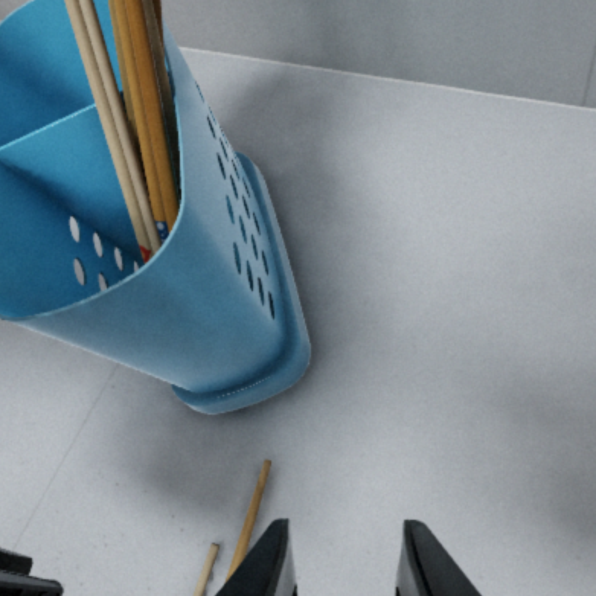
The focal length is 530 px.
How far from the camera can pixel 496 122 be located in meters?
0.315

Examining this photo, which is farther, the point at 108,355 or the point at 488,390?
the point at 488,390

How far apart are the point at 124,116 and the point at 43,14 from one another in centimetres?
8.7

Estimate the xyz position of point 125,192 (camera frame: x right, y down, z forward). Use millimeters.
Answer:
(-72, -43, 235)

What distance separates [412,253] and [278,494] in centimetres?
15.0

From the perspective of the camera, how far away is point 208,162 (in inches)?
8.94

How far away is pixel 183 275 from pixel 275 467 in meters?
0.130

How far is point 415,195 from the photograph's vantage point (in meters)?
0.312

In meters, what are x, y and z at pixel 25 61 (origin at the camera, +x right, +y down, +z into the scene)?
(-0.127, -0.109, 0.272)

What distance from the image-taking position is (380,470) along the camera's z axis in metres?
0.251

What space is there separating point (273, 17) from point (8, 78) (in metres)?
0.170

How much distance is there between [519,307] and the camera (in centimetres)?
26.3

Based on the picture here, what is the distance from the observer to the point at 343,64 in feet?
1.199

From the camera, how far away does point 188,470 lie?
285mm

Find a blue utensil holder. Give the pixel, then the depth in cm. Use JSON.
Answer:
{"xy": [32, 189], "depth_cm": 25.0}

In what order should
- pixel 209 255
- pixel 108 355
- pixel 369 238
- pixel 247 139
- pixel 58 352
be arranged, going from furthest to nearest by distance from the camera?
pixel 247 139
pixel 58 352
pixel 369 238
pixel 108 355
pixel 209 255

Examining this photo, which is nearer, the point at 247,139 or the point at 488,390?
the point at 488,390

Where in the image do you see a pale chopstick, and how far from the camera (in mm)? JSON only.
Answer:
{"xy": [125, 180], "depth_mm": 232}

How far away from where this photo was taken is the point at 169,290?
0.610 ft
